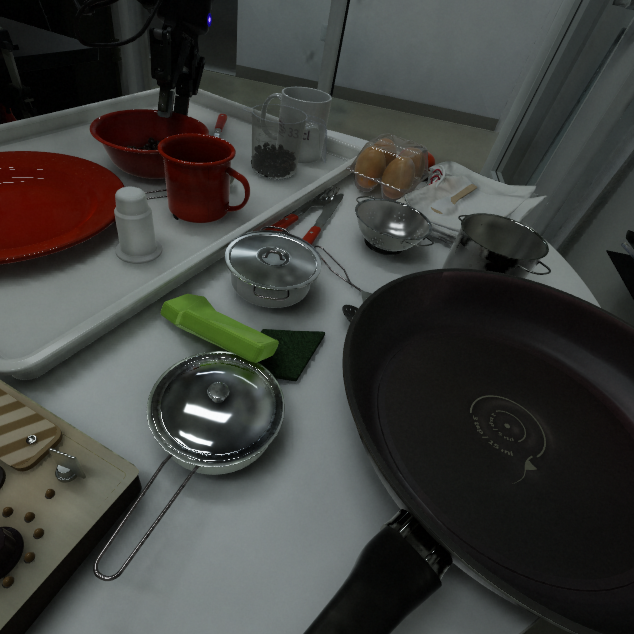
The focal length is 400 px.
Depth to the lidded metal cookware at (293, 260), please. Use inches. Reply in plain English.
Around 16.1 inches.

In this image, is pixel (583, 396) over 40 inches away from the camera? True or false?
False

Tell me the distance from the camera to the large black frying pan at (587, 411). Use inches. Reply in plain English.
15.2 inches or so.

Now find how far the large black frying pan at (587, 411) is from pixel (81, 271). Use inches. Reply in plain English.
Close to 19.9 inches.

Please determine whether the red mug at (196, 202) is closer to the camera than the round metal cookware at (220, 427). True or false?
False

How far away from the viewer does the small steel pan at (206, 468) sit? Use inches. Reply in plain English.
It's about 10.4 inches away.

